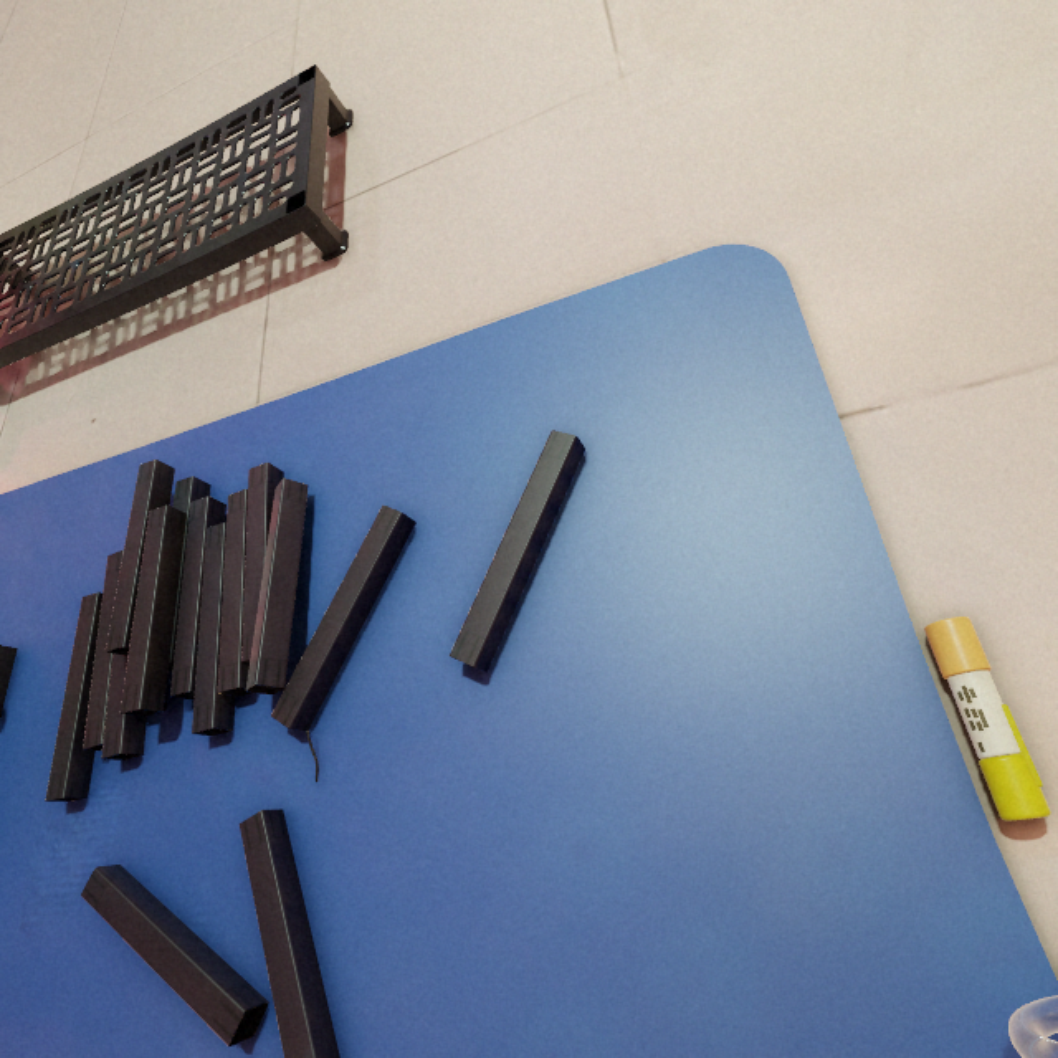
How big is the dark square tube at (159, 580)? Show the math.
Physical span ≈ 16.9 cm
Edge pixels: (140, 715), (170, 506)
Span in pixels = √((170 - 140)² + (715 - 506)²) = 211 px
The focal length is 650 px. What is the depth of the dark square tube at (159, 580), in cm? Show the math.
Distance = focal length × physical span / span in pixels = 650 × 16.9 / 211 = 52.1 cm
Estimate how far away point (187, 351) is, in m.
0.696
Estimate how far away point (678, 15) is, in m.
0.594
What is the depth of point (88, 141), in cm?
99.3
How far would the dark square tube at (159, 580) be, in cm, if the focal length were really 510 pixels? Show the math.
Distance = focal length × physical span / span in pixels = 510 × 16.9 / 211 = 40.8 cm
